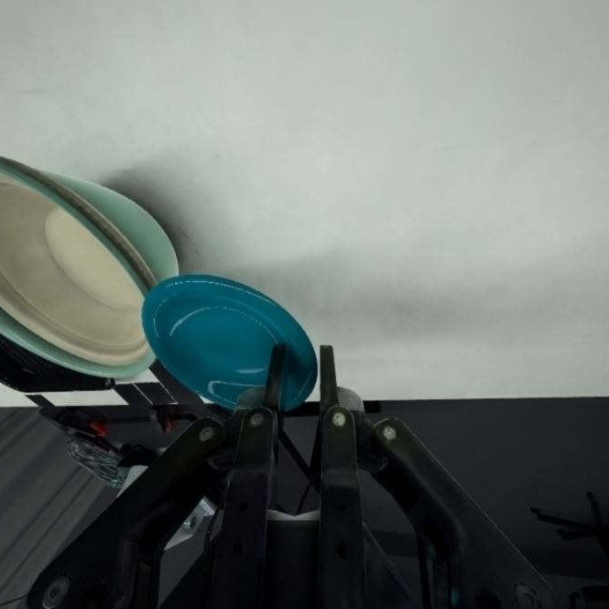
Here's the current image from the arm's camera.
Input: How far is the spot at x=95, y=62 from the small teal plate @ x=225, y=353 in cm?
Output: Around 20.4 cm.
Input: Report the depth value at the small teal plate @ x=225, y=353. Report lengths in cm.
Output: Around 15.9 cm.
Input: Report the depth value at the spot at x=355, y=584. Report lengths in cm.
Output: Around 6.2 cm.
